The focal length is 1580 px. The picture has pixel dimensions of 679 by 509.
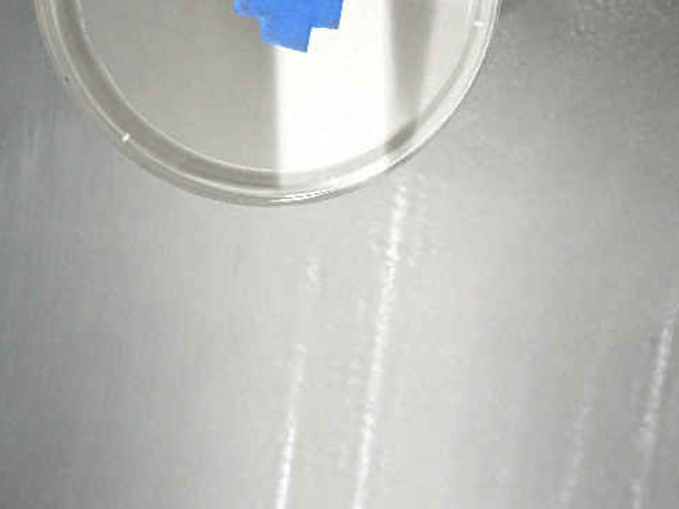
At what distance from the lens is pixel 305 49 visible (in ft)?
1.036

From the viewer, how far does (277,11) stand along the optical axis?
0.314 meters

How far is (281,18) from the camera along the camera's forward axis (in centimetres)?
31.4

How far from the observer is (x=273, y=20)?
31.4 centimetres
